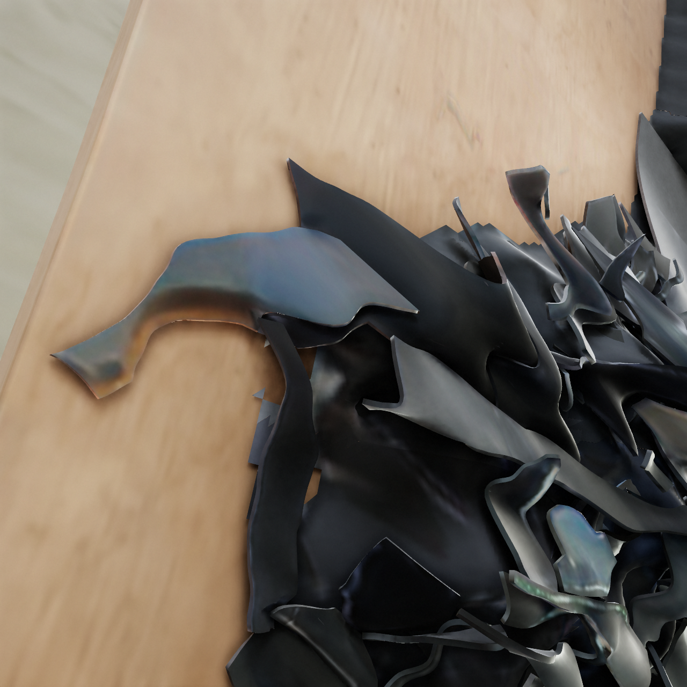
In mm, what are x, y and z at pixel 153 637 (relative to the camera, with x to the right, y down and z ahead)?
(-38, 58, 114)

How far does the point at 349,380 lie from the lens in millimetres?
147

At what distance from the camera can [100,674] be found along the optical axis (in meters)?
0.11

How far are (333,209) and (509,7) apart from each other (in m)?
0.15

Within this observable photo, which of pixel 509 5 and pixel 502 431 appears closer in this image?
pixel 502 431

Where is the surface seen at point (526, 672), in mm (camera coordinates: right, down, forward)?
(43, 77, 134)

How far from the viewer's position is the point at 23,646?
10.0cm

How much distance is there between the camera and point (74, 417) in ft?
0.36

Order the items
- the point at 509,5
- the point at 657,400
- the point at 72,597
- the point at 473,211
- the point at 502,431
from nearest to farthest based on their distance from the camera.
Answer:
the point at 72,597, the point at 502,431, the point at 657,400, the point at 473,211, the point at 509,5

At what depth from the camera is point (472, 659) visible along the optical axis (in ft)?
0.44

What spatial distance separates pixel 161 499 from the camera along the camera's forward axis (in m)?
0.12

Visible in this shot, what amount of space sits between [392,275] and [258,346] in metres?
0.04

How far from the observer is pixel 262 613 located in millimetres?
123

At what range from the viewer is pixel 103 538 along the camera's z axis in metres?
0.11

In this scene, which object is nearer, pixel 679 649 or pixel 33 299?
pixel 33 299

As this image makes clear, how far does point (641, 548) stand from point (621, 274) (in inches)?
3.46

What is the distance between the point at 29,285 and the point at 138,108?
4.5cm
